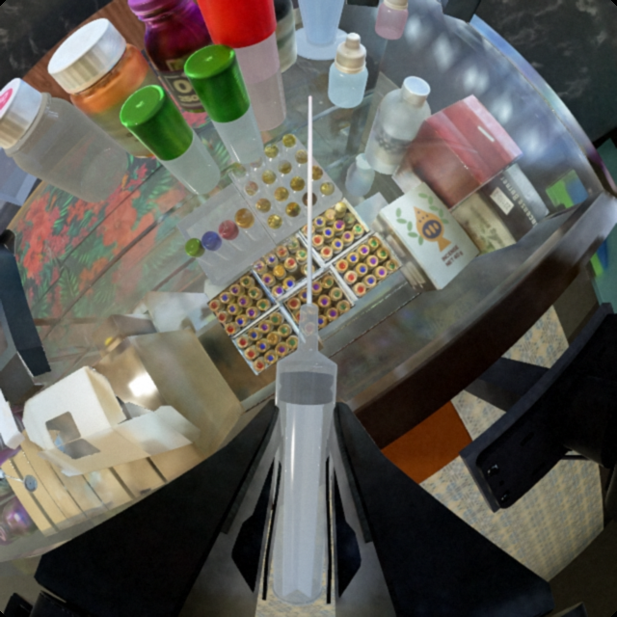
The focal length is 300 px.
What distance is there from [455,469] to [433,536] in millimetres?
1461

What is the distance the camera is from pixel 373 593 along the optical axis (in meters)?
0.03

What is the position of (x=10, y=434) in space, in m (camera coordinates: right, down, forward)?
(-0.293, 0.124, 0.167)

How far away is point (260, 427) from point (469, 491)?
1578mm

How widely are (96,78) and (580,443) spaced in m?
0.39

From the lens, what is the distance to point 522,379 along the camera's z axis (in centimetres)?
23.8

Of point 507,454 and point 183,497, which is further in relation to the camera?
point 507,454

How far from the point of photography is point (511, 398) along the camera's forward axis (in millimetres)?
242

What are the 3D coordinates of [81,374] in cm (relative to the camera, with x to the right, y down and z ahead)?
(-16.2, 4.7, 16.6)

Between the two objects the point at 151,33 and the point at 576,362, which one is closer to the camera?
the point at 151,33

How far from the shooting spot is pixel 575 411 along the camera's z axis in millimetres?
147

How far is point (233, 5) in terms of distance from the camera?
0.254 feet

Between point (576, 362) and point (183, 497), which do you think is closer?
point (183, 497)

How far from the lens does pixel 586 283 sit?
1.11 m

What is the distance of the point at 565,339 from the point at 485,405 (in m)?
0.59

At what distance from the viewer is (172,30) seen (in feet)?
0.36

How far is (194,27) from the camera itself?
11.4 cm

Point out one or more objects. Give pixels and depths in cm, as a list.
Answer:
- white carton (69, 414): 16.6 cm
- green cap bottle (246, 141): 16.2 cm
- clear syringe (317, 391): 8.2 cm
